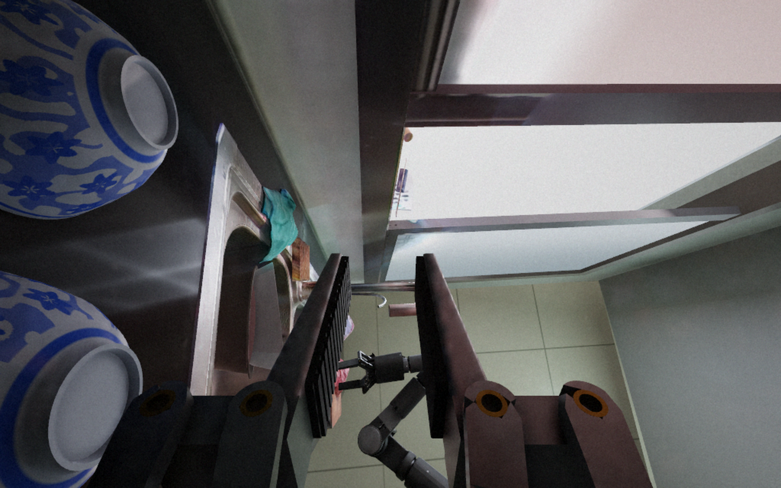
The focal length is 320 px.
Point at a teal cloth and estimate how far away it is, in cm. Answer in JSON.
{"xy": [274, 200], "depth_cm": 54.9}
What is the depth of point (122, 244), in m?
0.211
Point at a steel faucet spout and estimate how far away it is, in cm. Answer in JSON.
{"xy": [403, 286], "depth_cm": 79.7}
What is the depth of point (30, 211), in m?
0.148
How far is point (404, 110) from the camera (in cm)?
46.1
